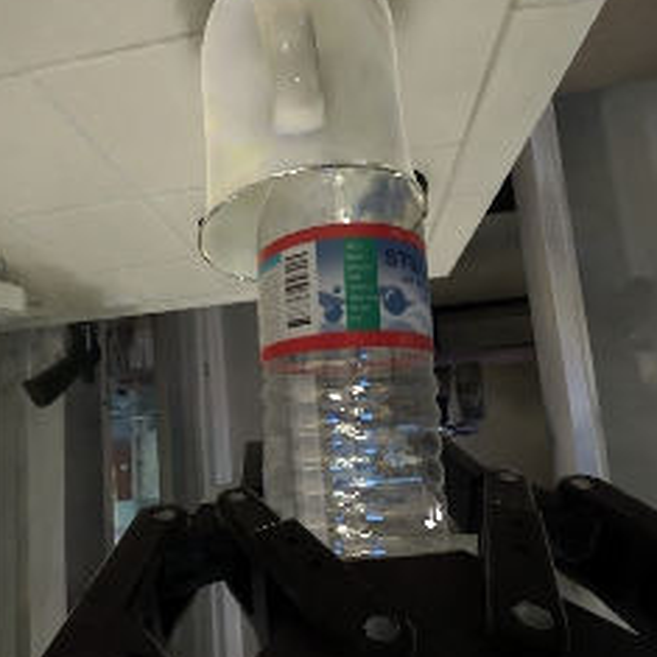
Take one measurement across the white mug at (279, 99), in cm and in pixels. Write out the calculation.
Real size ≈ 6.8 cm
Endpoints: (204, 115), (396, 77)
Size in the image = √((396 - 204)² + (115 - 77)²) = 196 px
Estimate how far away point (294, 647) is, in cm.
7.4
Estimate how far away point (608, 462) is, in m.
1.35
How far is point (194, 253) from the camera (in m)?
0.41
